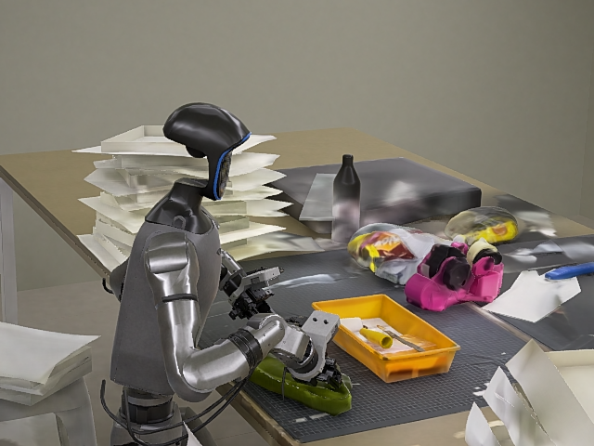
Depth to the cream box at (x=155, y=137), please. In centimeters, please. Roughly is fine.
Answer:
304
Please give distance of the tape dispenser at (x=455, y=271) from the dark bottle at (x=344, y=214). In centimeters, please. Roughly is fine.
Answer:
52
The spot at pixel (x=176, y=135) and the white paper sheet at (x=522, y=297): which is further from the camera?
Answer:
white paper sheet at (x=522, y=297)
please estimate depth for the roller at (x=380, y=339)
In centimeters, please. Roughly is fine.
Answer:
235
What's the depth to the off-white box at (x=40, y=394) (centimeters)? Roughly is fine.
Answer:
267
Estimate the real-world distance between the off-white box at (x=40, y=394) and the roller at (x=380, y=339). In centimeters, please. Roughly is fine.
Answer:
76
